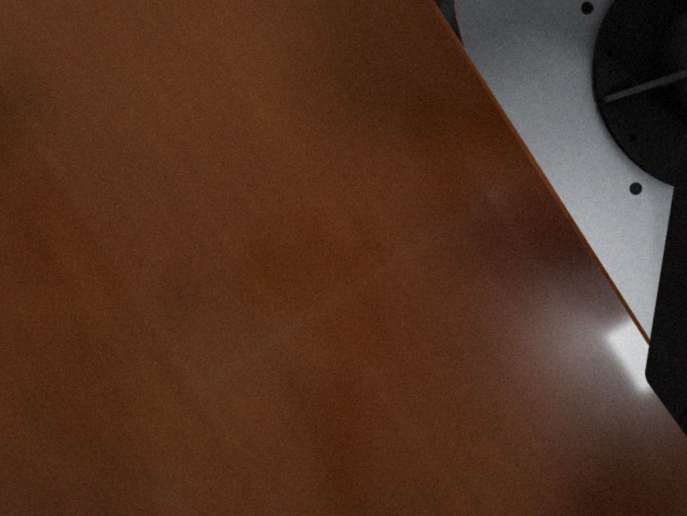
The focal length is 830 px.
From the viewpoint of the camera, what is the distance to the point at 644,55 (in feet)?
2.704

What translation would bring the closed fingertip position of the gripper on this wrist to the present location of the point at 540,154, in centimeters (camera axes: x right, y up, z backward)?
(20.1, 10.5, -75.1)

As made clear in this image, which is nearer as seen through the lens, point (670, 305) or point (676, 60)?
point (670, 305)

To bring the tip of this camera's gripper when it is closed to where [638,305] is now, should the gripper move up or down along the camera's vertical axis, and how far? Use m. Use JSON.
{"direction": "down", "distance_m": 0.047}

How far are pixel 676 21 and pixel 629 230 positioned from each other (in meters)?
0.209

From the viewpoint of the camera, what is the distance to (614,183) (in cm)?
83.8

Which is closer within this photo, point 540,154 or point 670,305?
point 670,305

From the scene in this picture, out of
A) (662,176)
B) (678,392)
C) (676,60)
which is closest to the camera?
(678,392)

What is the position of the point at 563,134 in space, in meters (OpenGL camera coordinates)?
(0.221, 0.124, -0.835)

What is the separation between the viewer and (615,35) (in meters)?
0.822

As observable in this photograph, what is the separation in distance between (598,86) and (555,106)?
45 mm

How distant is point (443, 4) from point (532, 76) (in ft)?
0.672

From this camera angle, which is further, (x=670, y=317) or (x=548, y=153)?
(x=548, y=153)

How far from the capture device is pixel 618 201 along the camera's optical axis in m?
0.839

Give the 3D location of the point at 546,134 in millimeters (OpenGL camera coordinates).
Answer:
(204, 124, -834)

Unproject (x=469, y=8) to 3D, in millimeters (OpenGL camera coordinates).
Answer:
(125, 249, -827)

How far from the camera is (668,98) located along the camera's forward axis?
0.816 metres

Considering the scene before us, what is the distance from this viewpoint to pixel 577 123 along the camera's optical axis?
0.835 m

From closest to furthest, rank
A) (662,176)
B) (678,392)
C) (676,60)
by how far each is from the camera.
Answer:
(678,392)
(676,60)
(662,176)

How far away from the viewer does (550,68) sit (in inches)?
32.74

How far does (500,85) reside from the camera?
831 millimetres

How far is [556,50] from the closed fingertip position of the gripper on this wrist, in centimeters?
80.6

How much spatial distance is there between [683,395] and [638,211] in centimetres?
80.8

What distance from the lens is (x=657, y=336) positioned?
8.6cm

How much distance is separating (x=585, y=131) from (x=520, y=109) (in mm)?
69
